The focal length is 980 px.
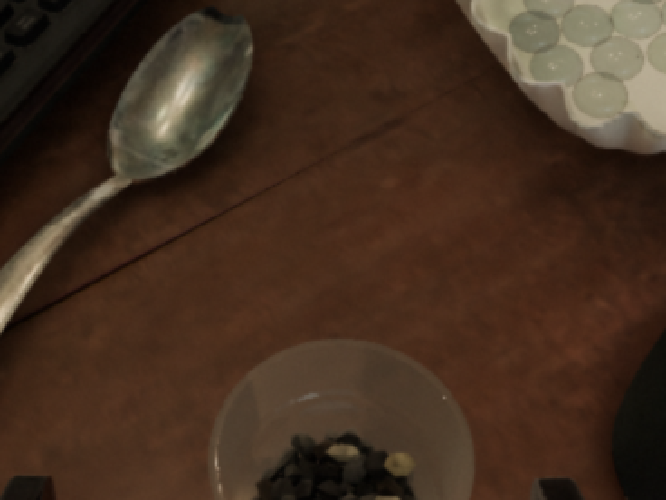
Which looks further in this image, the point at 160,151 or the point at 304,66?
the point at 304,66

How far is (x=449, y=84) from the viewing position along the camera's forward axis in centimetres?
34.3

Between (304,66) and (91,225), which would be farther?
(304,66)

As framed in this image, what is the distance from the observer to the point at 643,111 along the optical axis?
0.33 meters

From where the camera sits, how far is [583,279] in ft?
0.97

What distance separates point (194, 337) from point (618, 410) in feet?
0.39

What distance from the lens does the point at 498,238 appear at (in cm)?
30.4

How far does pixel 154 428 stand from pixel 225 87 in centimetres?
12.0

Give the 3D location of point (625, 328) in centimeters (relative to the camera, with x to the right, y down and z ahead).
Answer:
(8.4, 2.3, 28.5)

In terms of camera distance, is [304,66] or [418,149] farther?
[304,66]

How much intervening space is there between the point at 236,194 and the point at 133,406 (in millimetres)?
79

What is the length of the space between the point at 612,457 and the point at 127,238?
15.5cm

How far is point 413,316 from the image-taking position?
0.29m

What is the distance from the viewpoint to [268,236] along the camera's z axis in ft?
1.00

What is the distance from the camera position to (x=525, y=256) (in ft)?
0.98

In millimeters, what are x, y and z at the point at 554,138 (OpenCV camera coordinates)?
(73, -37, 328)

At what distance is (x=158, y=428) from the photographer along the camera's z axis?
265mm
